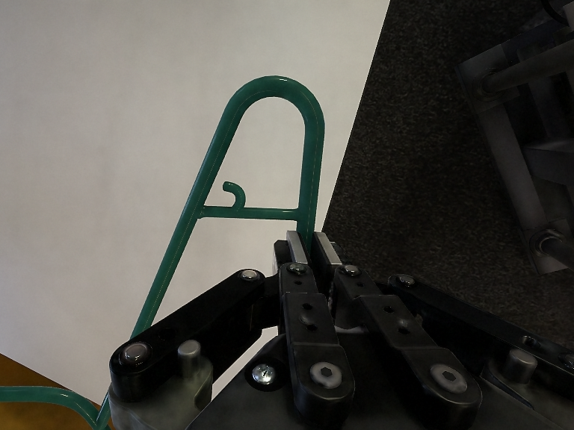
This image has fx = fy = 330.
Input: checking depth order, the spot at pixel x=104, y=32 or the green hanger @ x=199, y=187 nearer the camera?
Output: The green hanger @ x=199, y=187.
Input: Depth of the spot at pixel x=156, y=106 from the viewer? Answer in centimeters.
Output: 38.7 cm.
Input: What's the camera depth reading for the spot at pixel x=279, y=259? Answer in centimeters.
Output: 14.2 cm.
